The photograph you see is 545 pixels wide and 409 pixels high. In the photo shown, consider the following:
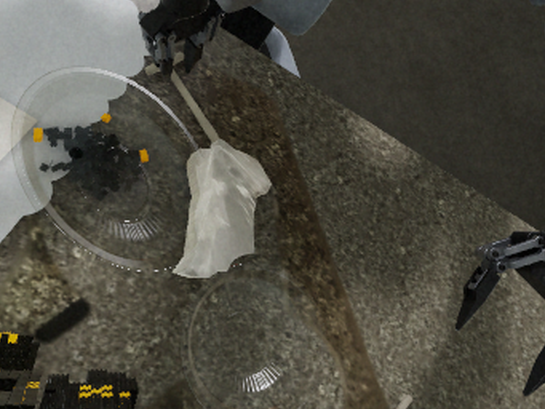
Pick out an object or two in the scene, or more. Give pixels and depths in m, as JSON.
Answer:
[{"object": "empty clear bowl", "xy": [251, 369], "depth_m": 0.602}, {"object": "crumpled bag", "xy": [243, 184], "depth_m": 0.563}]

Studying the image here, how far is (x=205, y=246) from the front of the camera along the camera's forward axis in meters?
0.527

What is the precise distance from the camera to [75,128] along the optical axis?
55.4 cm

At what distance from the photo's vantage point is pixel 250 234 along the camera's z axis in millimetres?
550

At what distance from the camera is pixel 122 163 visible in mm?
567

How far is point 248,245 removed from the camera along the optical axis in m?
0.546
